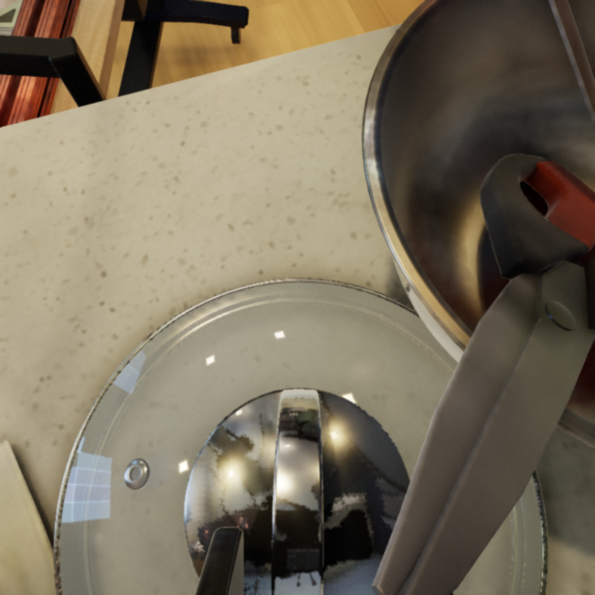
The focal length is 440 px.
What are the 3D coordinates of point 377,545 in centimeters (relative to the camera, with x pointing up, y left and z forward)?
(-7.6, -2.5, 13.5)

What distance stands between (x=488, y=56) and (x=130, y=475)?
22.1 cm

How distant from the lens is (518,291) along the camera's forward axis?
12.9 centimetres

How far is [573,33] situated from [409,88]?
0.06 m

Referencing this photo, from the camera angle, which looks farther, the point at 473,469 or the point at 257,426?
the point at 257,426

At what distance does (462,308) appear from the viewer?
192 millimetres

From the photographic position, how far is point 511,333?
11.5 centimetres

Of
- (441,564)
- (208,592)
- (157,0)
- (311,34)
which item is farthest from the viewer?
(311,34)

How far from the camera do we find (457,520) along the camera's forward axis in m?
0.07

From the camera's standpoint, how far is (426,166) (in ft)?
0.67

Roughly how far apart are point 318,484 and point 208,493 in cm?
4.9

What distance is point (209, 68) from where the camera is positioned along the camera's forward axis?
145.7 centimetres

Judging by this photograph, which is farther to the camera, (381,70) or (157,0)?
(157,0)

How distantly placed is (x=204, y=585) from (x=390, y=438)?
0.252 feet

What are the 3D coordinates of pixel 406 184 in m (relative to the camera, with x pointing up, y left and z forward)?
(0.051, -0.049, 0.197)

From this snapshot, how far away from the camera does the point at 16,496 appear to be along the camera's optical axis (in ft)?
0.54

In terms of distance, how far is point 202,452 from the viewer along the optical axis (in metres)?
0.15
